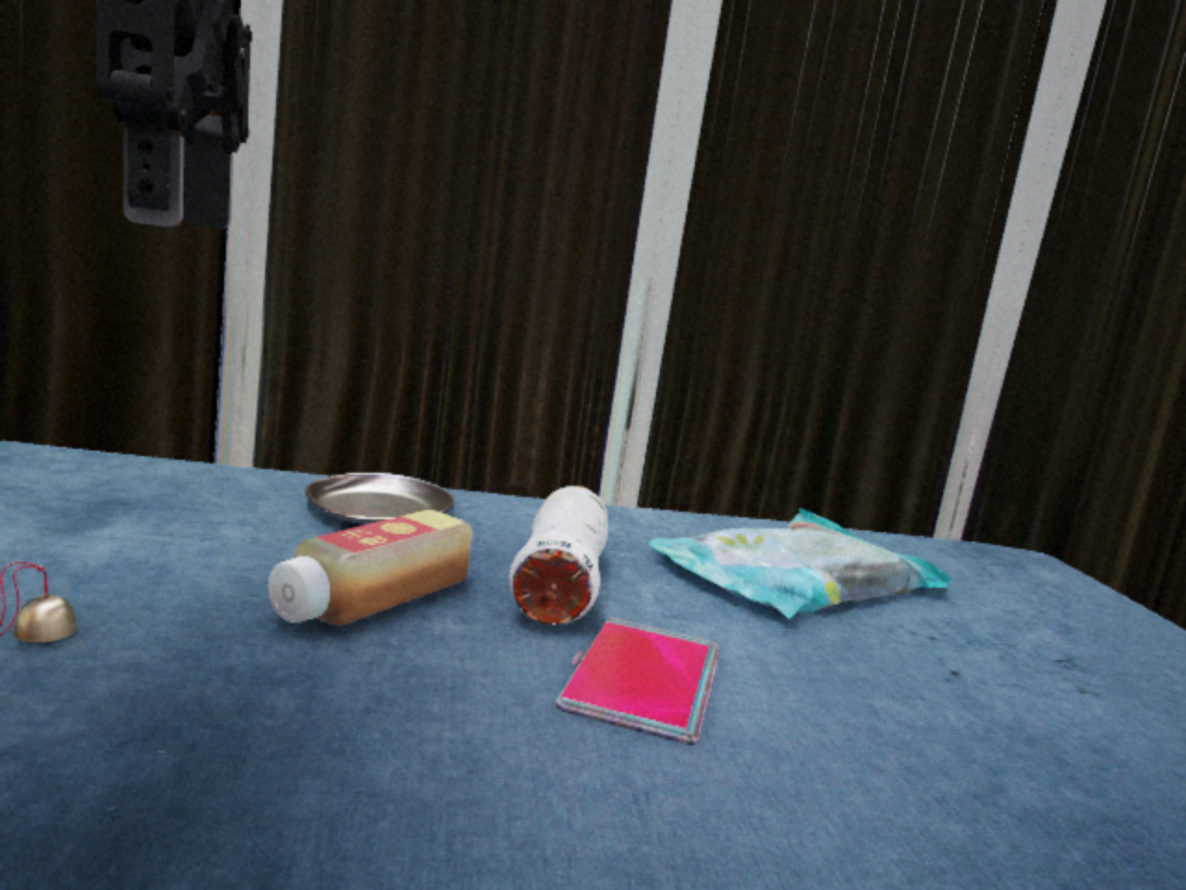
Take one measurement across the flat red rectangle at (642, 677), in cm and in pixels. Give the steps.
Physical span ≈ 8.1 cm
Opposite edges: (580, 662), (709, 695)
Span in pixels = sqrt((709 - 580)^2 + (695 - 662)^2) = 133 px
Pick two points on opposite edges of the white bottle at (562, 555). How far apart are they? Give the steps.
Physical span ≈ 5.3 cm
Opposite edges: (528, 539), (598, 573)
Span in pixels = sqrt((598 - 528)^2 + (573 - 539)^2) = 78 px
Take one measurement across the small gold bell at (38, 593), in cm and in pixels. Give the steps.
Physical span ≈ 4.1 cm
Opposite edges: (38, 565), (38, 641)
Span in pixels = 641 - 565 = 76 px
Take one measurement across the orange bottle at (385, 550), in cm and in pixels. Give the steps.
Physical span ≈ 5.8 cm
Opposite edges: (376, 523), (403, 602)
Span in pixels = sqrt((403 - 376)^2 + (602 - 523)^2) = 83 px
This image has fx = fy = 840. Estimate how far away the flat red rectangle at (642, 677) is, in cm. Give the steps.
Distance = focal length * physical span / span in pixels = 840 * 8.1 / 133 = 51.2 cm
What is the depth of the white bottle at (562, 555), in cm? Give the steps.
Distance = focal length * physical span / span in pixels = 840 * 5.3 / 78 = 57.1 cm
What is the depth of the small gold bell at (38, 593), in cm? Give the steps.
Distance = focal length * physical span / span in pixels = 840 * 4.1 / 76 = 45.3 cm
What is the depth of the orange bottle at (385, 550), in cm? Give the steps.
Distance = focal length * physical span / span in pixels = 840 * 5.8 / 83 = 58.7 cm
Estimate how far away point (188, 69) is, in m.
0.35
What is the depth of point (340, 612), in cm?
53.1
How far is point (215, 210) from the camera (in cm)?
43.4
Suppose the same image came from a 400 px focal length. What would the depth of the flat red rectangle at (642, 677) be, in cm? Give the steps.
Distance = focal length * physical span / span in pixels = 400 * 8.1 / 133 = 24.4 cm
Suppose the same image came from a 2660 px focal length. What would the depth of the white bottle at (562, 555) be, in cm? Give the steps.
Distance = focal length * physical span / span in pixels = 2660 * 5.3 / 78 = 180.7 cm
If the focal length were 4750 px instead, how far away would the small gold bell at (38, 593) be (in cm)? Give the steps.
Distance = focal length * physical span / span in pixels = 4750 * 4.1 / 76 = 256.2 cm
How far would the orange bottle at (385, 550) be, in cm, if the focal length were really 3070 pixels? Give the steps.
Distance = focal length * physical span / span in pixels = 3070 * 5.8 / 83 = 214.5 cm
